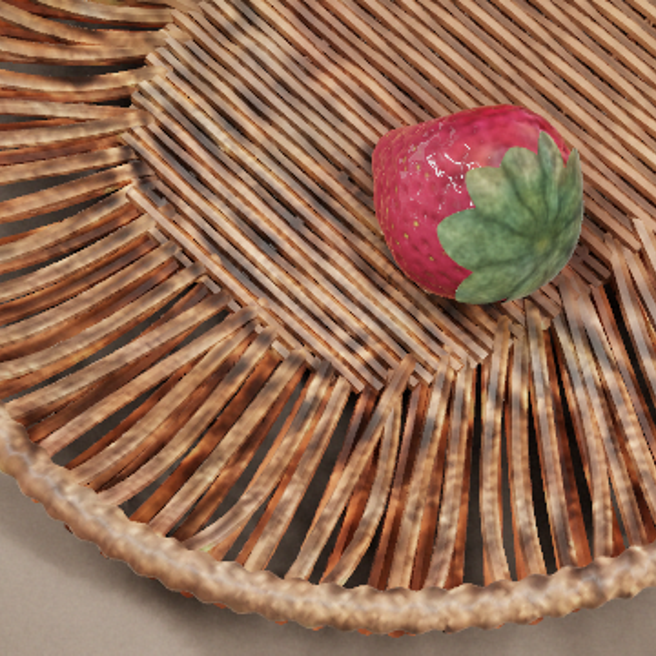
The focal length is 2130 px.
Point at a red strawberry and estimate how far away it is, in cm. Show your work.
Position in the image: (456, 228)
Opposite edges: (375, 210), (582, 199)
Span in the image = sqrt((582 - 375)^2 + (210 - 199)^2) = 207 px
Actual span: about 3.3 cm
Distance = focal length * actual span / span in the image = 2130 * 3.3 / 207 = 34.0 cm
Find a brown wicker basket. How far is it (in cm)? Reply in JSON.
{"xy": [245, 82], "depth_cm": 36.9}
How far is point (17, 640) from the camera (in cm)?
35.5
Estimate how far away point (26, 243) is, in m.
0.36
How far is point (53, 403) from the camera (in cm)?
34.4
